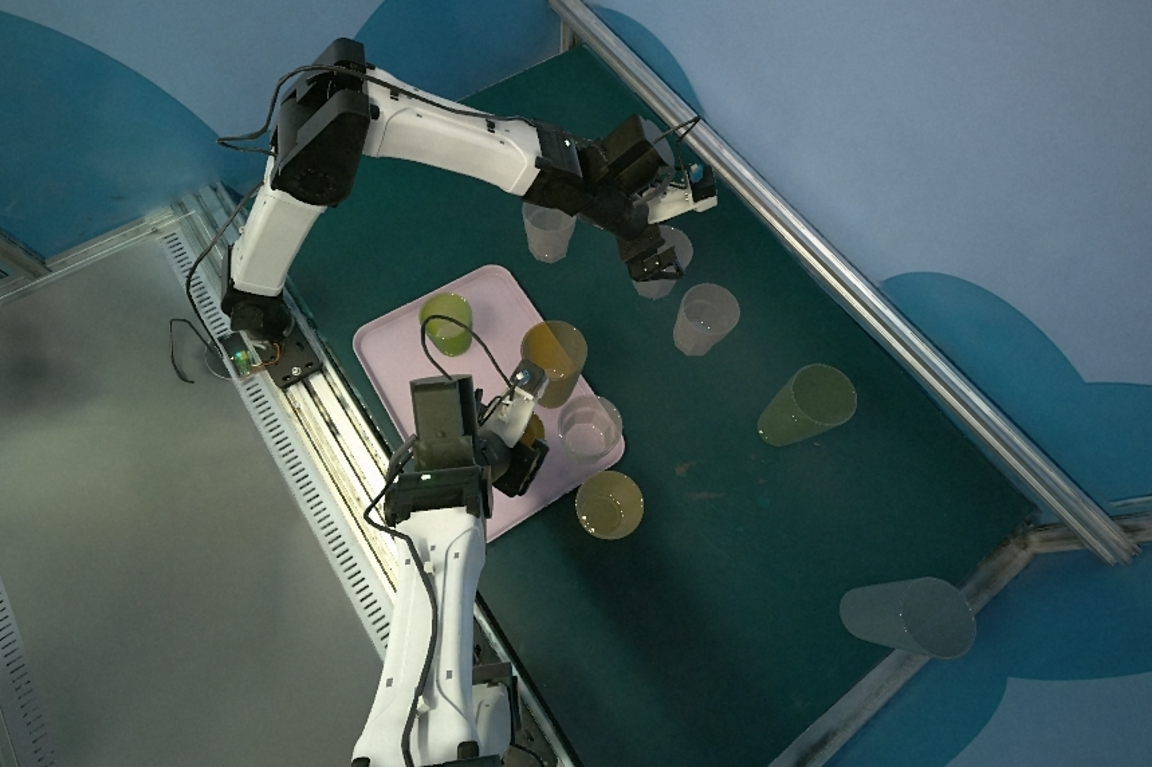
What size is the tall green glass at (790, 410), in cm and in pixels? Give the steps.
Actual span ~ 14.2 cm
Opposite edges: (757, 427), (850, 381)
Apparent span = sqrt((850 - 757)**2 + (427 - 381)**2) = 104 px
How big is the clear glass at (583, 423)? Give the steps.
Actual span ~ 8.8 cm
Opposite edges: (564, 405), (610, 450)
Apparent span = sqrt((610 - 564)**2 + (450 - 405)**2) = 64 px
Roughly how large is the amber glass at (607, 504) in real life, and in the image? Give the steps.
Actual span ~ 8.5 cm
Opposite edges: (575, 504), (643, 504)
Apparent span = 643 - 575 = 68 px
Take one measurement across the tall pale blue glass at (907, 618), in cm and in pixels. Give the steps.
Actual span ~ 8.6 cm
Opposite edges: (900, 650), (918, 578)
Apparent span = sqrt((918 - 900)**2 + (650 - 578)**2) = 74 px
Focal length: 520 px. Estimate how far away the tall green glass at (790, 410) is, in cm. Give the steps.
Distance from the camera = focal length * actual span / apparent span = 520 * 14.2 / 104 = 71.0 cm
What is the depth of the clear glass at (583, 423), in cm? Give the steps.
Distance from the camera = focal length * actual span / apparent span = 520 * 8.8 / 64 = 71.5 cm
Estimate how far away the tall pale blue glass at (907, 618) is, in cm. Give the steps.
Distance from the camera = focal length * actual span / apparent span = 520 * 8.6 / 74 = 60.4 cm
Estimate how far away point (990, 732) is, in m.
0.556
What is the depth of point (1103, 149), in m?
0.508
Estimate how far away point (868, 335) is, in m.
0.868
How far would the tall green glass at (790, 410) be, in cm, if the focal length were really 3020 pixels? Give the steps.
Distance from the camera = focal length * actual span / apparent span = 3020 * 14.2 / 104 = 412.3 cm
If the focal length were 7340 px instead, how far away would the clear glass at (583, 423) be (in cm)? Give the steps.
Distance from the camera = focal length * actual span / apparent span = 7340 * 8.8 / 64 = 1009.3 cm
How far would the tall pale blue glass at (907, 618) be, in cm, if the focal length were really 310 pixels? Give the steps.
Distance from the camera = focal length * actual span / apparent span = 310 * 8.6 / 74 = 36.0 cm
